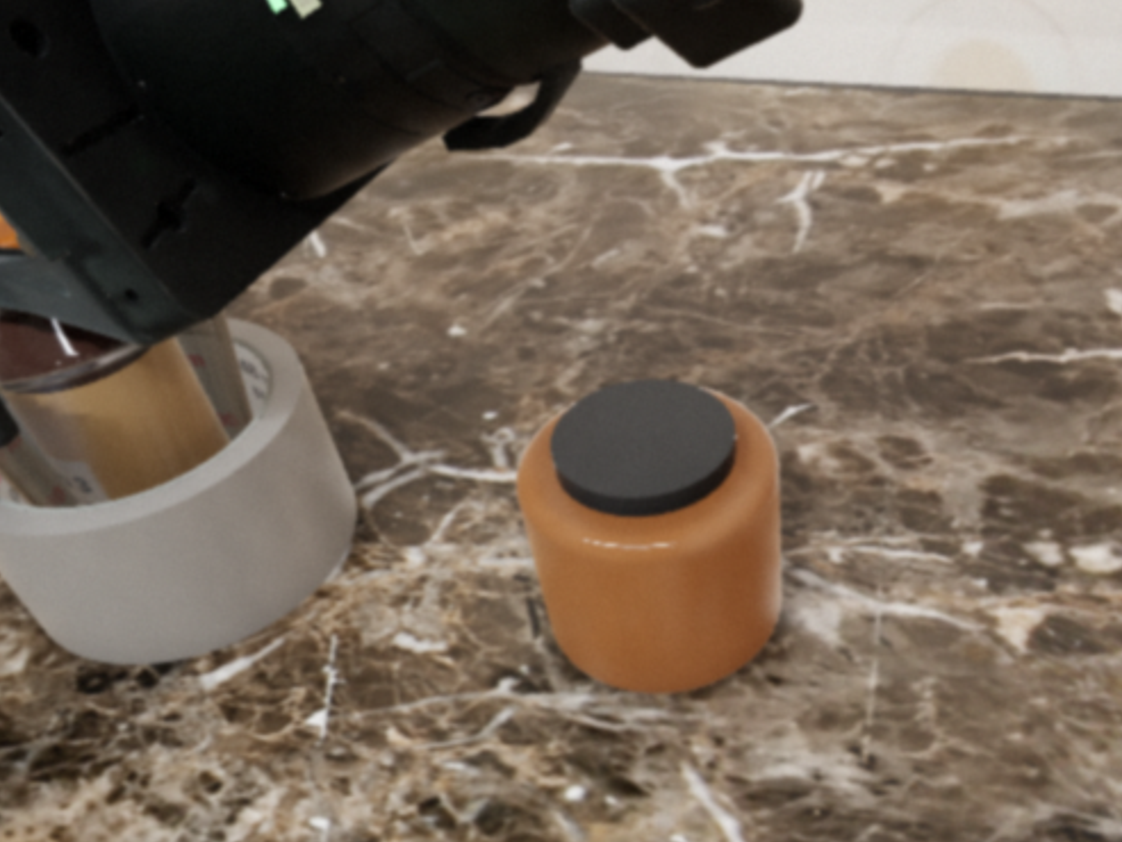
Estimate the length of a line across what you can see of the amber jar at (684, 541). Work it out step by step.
True size ≈ 6.0 cm
Edge pixels: (533, 559), (780, 530)
Apparent size = √((780 - 533)² + (559 - 530)²) = 249 px
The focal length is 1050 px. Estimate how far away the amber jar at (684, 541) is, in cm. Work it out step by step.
Depth = focal length × true size / apparent size = 1050 × 6.0 / 249 = 25.3 cm
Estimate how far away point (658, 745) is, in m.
0.261
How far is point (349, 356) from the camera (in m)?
0.390
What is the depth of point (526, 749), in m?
0.263
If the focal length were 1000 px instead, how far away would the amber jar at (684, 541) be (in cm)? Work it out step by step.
Depth = focal length × true size / apparent size = 1000 × 6.0 / 249 = 24.1 cm
